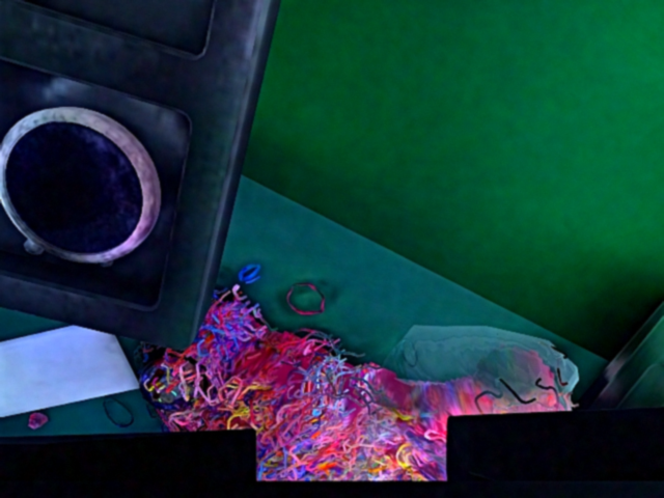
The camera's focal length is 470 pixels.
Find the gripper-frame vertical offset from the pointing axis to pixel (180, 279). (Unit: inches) Up 1.4 inches
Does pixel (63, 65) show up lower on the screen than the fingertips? No
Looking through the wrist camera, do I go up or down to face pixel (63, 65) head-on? Up
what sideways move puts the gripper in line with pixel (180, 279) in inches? Left 2.0 inches
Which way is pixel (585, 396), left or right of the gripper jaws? Right
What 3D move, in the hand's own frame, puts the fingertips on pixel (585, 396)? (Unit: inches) Right 7.2 inches, down 2.7 inches and forward 9.6 inches
